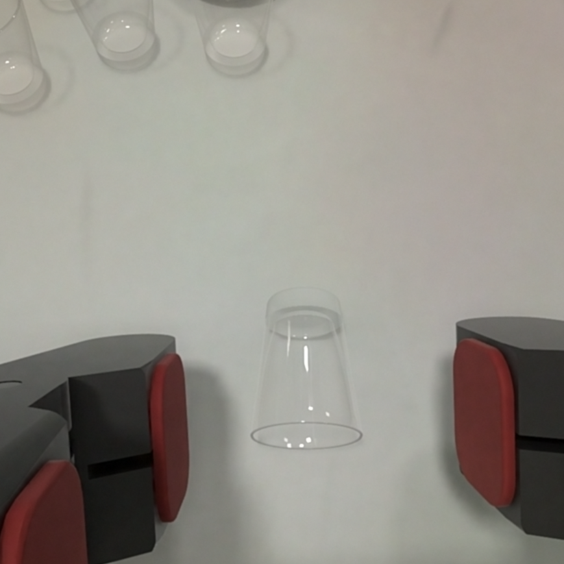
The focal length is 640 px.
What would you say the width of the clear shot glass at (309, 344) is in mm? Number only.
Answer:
27
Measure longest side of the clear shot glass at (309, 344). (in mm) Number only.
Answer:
52
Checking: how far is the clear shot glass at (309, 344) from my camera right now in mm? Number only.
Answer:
189
